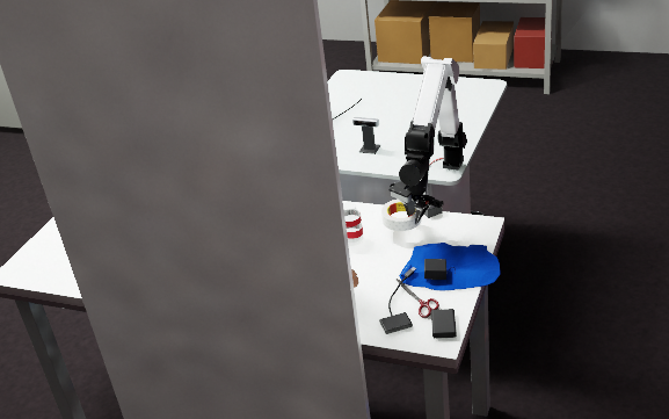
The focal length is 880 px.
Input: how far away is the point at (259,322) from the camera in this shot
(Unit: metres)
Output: 2.23m
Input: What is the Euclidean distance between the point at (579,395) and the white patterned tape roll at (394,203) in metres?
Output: 1.00m
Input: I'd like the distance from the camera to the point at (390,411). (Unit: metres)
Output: 2.99m
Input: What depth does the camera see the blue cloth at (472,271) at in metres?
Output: 2.35m
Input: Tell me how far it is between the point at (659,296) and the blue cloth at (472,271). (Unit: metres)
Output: 1.30m
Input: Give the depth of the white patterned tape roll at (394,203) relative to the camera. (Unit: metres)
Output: 2.55m
